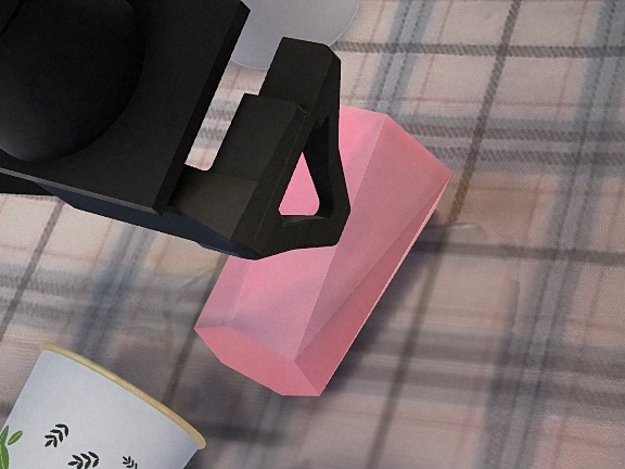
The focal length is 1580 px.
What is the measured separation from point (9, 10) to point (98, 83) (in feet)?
0.14

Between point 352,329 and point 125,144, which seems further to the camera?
point 352,329

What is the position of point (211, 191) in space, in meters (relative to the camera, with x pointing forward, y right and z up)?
(0.447, -0.029, 0.012)

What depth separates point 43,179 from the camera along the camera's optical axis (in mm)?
455

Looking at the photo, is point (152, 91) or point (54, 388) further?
point (54, 388)

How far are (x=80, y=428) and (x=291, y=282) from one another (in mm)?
92

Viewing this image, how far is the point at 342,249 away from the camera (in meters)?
0.58

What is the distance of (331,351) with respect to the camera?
1.923 feet

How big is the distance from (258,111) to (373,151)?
139 millimetres

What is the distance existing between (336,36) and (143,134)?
290 mm

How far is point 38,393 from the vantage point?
0.57 metres

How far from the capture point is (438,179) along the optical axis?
23.84 inches

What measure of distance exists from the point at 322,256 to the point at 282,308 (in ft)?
0.08

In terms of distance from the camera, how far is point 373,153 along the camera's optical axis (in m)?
0.59

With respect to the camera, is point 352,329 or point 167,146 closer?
point 167,146

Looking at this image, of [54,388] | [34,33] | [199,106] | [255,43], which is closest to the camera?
[34,33]

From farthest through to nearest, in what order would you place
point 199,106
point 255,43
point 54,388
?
point 255,43 → point 54,388 → point 199,106

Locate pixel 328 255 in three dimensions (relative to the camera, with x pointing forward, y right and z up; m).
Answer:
(0.580, 0.006, -0.008)

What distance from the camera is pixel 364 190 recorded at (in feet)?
1.93

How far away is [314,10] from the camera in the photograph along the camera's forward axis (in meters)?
0.70

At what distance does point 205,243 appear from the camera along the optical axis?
45.4 centimetres

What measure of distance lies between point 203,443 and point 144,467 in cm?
2.9

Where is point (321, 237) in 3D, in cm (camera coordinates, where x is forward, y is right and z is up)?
(50.8, 0.3, -0.1)
